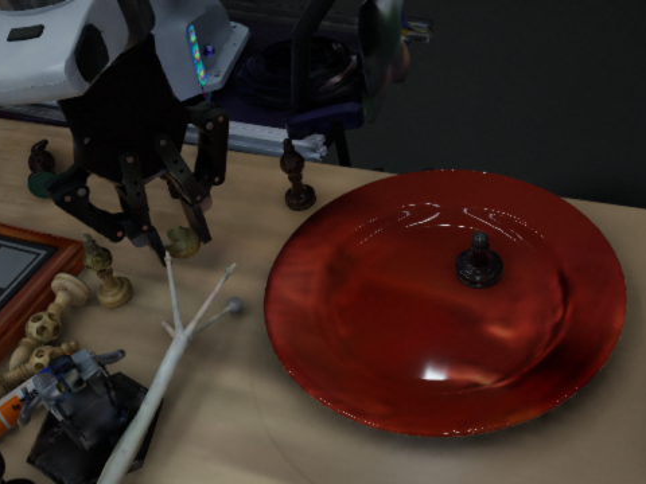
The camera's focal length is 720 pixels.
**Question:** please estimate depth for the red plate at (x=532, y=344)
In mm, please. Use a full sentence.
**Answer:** The depth of the red plate at (x=532, y=344) is 487 millimetres.

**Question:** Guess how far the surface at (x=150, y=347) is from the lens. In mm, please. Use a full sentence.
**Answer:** In this image, the depth of the surface at (x=150, y=347) is roughly 545 millimetres.

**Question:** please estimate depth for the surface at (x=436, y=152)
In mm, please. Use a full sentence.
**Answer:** As far as I can tell, the surface at (x=436, y=152) is 2202 millimetres from the camera.

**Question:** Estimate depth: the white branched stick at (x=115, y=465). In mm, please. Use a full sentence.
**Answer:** The distance from the camera to the white branched stick at (x=115, y=465) is 443 millimetres.

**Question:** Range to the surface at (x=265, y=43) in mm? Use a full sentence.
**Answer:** The surface at (x=265, y=43) is at a depth of 1063 millimetres.

